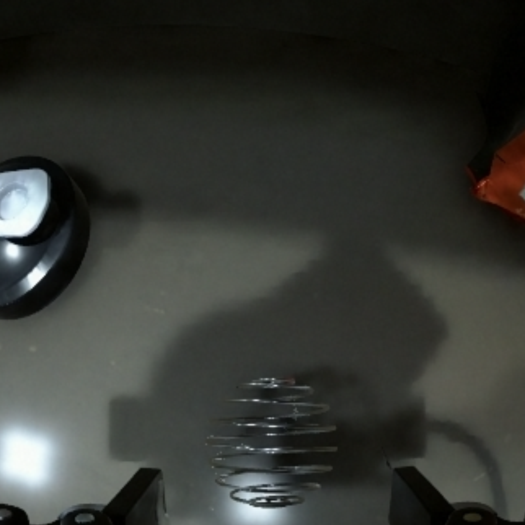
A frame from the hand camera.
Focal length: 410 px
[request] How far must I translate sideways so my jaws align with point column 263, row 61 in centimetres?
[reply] 0.8 cm left
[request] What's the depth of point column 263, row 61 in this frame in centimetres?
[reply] 25.0 cm
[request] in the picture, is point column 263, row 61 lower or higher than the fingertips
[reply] higher
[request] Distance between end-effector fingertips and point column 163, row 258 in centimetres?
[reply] 13.0 cm
